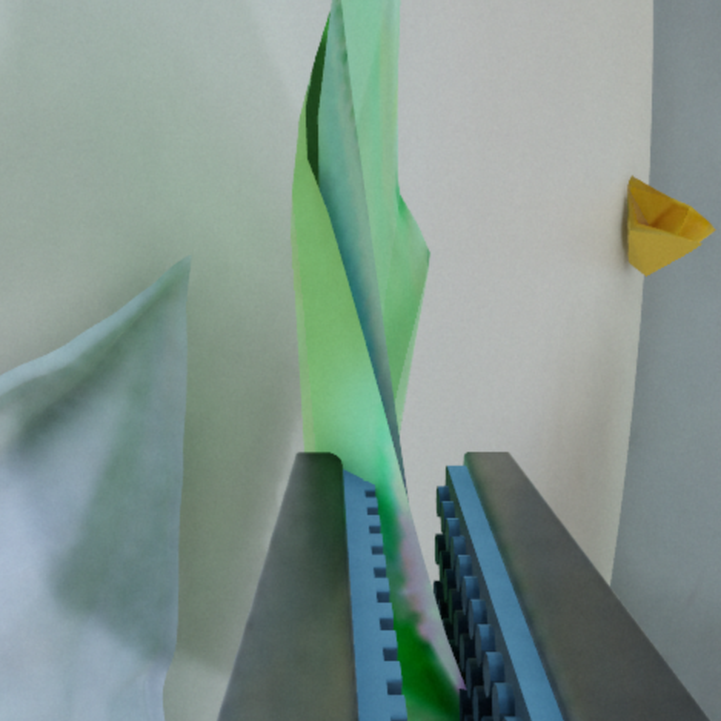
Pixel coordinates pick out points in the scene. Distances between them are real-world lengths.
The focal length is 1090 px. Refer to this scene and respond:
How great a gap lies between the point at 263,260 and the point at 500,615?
6.80 inches

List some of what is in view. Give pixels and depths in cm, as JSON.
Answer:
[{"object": "yellow folded paper", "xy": [675, 231], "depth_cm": 71.2}]

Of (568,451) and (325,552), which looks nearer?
(325,552)

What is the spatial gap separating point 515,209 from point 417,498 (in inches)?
5.72

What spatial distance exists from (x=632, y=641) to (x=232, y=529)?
0.568 feet

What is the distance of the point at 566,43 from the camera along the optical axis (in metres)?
0.508

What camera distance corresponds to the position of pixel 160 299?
0.563 feet

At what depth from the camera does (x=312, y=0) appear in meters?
0.258

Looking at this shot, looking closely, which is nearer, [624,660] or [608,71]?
[624,660]

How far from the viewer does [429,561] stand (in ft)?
1.232

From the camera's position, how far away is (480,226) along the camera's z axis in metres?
0.402

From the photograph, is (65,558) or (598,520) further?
(598,520)

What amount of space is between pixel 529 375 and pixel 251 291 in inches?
10.68

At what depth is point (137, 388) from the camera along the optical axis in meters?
0.172

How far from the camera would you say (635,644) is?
0.243 ft

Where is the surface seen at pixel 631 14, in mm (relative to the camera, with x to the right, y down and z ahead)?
(161, -206, 661)

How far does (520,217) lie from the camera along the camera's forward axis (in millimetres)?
454

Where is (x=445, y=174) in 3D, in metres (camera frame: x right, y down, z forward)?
(0.028, -0.061, 0.359)
